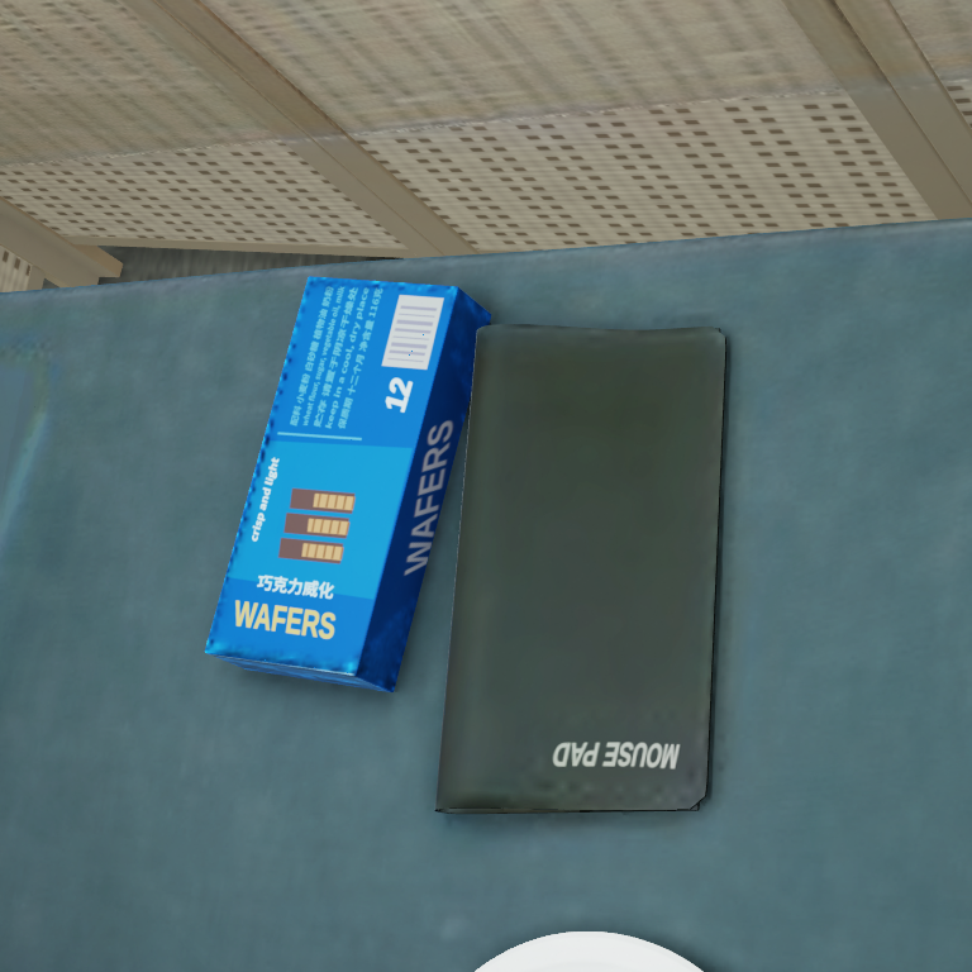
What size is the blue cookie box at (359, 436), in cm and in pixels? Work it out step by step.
Actual size ≈ 21.7 cm
Edge pixels: (297, 678), (400, 282)
Size in pixels = sqrt((400 - 297)^2 + (678 - 282)^2) = 409 px
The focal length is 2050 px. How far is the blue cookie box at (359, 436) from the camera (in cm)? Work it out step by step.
Depth = focal length * actual size / size in pixels = 2050 * 21.7 / 409 = 108.8 cm
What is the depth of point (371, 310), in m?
1.096
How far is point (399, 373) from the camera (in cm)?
107.6
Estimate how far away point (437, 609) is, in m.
1.069
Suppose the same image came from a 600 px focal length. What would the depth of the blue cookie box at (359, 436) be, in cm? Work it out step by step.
Depth = focal length * actual size / size in pixels = 600 * 21.7 / 409 = 31.8 cm
